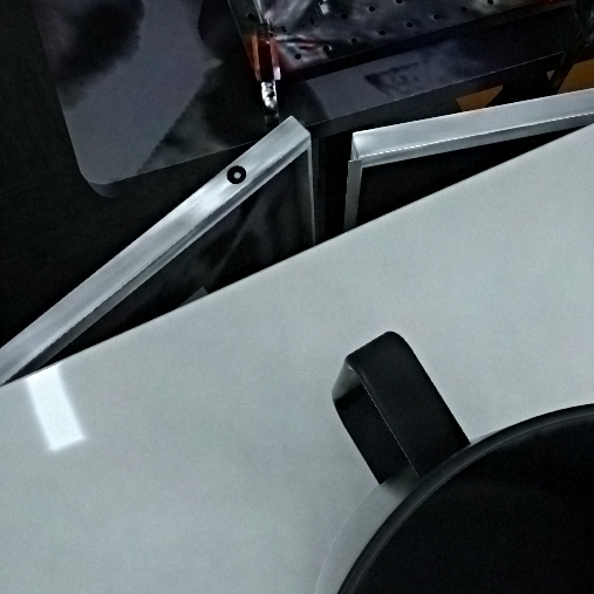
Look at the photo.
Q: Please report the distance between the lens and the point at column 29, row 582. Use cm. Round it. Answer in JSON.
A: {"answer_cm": 18}
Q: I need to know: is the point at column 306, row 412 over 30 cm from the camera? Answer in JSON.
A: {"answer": false}
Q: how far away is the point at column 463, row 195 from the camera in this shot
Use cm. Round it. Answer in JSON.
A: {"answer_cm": 24}
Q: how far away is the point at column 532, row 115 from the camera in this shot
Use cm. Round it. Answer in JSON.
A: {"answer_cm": 34}
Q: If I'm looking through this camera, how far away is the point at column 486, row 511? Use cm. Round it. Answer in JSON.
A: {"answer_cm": 14}
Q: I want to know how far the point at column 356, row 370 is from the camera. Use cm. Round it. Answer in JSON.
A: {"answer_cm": 9}
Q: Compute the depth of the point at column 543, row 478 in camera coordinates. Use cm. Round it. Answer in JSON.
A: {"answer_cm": 14}
